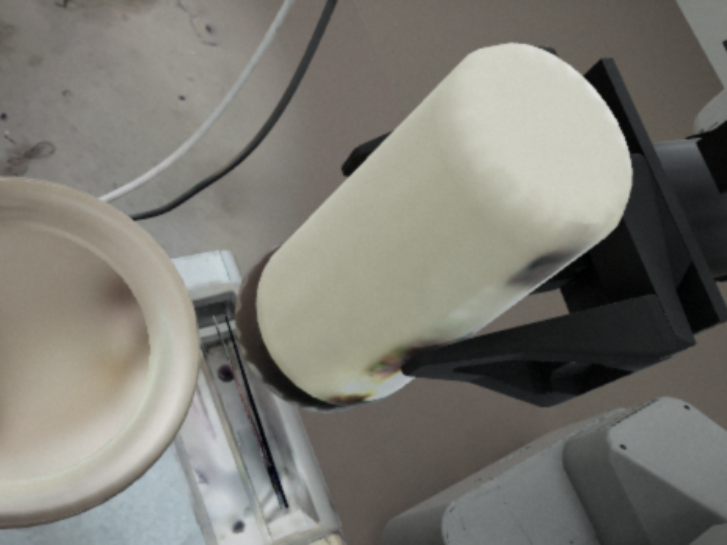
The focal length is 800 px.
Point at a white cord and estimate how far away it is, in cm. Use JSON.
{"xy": [212, 116], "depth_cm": 50.0}
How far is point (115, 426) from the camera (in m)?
0.29
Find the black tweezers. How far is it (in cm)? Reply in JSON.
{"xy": [279, 490], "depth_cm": 53.7}
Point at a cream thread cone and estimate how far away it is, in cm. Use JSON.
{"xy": [414, 270], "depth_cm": 21.6}
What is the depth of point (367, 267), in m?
0.23
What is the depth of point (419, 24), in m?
1.96
